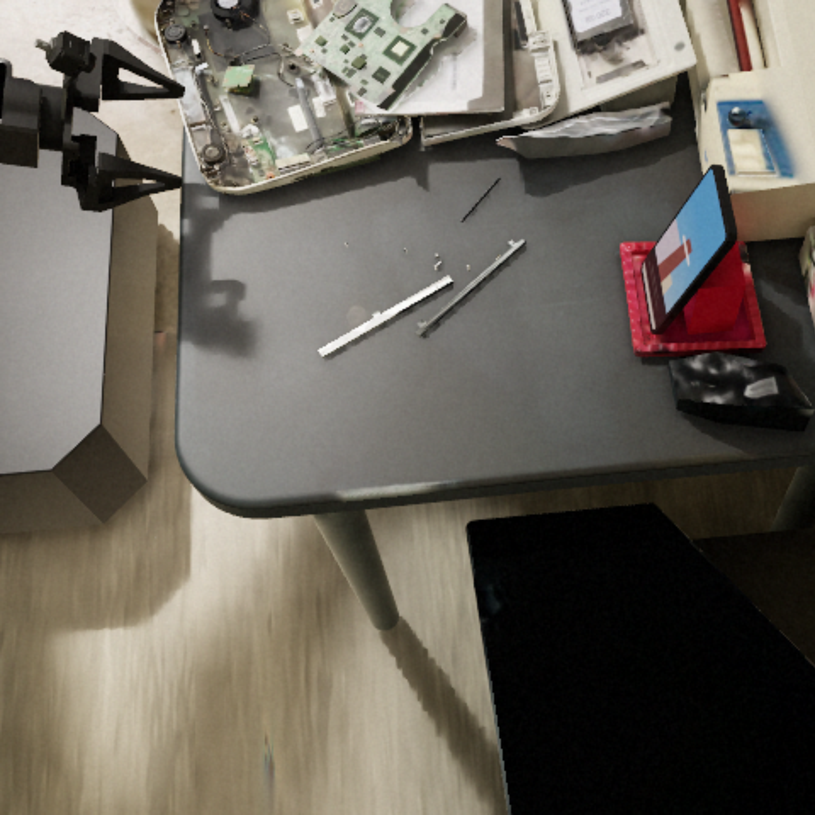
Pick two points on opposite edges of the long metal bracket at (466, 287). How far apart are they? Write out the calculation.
Physical span ≈ 14.0 cm
Endpoints: (416, 332), (521, 239)
Span in pixels = √((521 - 416)² + (332 - 239)²) = 140 px
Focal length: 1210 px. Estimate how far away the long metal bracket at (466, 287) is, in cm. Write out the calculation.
Depth = focal length × physical span / span in pixels = 1210 × 14.0 / 140 = 121.0 cm
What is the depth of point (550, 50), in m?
1.224
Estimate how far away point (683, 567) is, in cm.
108.7
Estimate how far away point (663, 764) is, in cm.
101.4
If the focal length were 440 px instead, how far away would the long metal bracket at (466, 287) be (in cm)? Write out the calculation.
Depth = focal length × physical span / span in pixels = 440 × 14.0 / 140 = 44.0 cm
